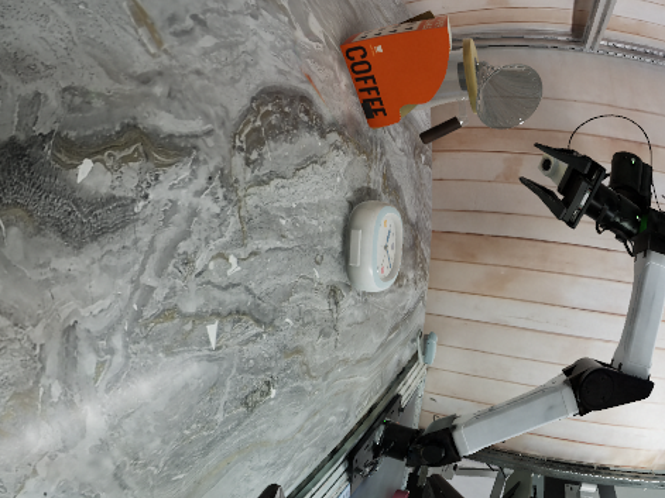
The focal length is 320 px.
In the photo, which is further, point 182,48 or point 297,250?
point 297,250

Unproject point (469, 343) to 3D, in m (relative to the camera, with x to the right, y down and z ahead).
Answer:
(0.334, 0.223, 0.704)

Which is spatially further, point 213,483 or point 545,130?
point 545,130

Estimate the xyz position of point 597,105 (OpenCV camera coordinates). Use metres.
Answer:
(0.559, -0.325, 0.471)

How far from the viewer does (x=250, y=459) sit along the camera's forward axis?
9.09 inches

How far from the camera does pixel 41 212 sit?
104mm

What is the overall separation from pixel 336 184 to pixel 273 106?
11.1 cm

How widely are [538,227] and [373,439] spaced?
543 millimetres

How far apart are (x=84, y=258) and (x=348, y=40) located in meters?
0.328

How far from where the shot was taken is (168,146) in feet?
0.533

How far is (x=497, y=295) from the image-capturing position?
66.0 centimetres

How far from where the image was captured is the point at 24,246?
97 millimetres

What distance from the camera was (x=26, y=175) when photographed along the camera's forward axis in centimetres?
9.5

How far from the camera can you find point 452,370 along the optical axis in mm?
730

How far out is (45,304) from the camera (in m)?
0.107

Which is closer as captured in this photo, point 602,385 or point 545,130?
point 602,385

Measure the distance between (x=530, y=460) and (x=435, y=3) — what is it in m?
1.073
